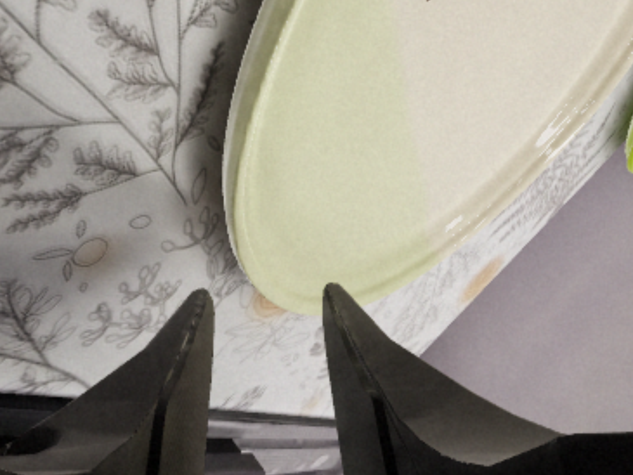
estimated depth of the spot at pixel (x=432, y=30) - 167 mm
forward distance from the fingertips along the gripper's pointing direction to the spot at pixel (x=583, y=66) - 125 mm
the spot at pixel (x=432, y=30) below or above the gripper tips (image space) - above
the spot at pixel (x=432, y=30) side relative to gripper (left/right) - right
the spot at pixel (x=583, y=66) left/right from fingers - right by 133 mm
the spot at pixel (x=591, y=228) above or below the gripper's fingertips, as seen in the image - above
